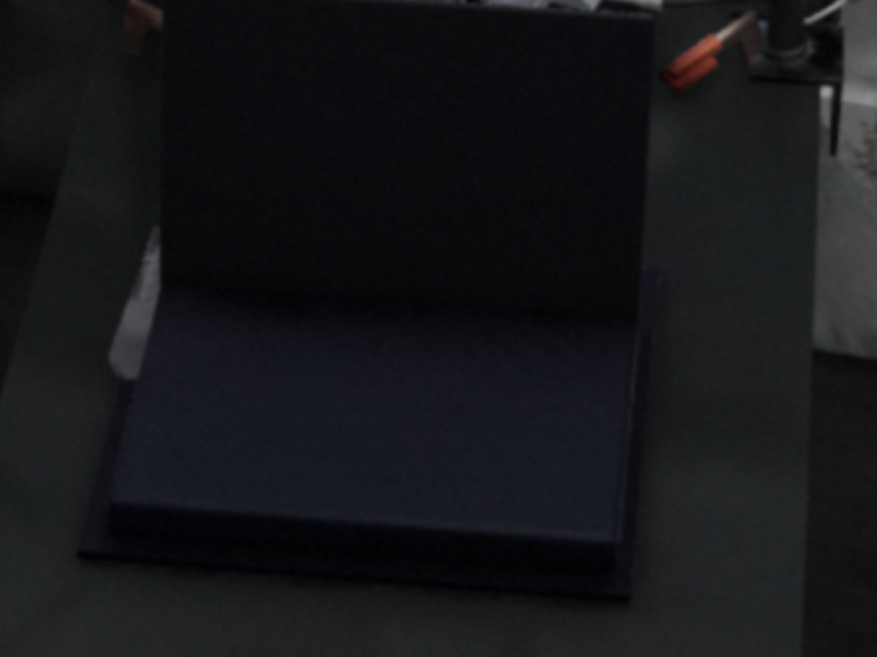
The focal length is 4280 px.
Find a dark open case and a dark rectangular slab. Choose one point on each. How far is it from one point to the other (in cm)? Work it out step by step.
Dark open case: at (451, 342), depth ~ 317.2 cm
Dark rectangular slab: at (609, 591), depth ~ 300.0 cm
Gap across the image ~ 19.2 cm
Depth gap = 317.2 - 300.0 = 17.2 cm
Total distance = sqrt(gap across the image**2 + depth gap**2) = sqrt(19.2**2 + 17.2**2) = 25.8 cm
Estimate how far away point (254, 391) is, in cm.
312.5
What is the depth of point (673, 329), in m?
3.26
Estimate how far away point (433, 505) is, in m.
3.02
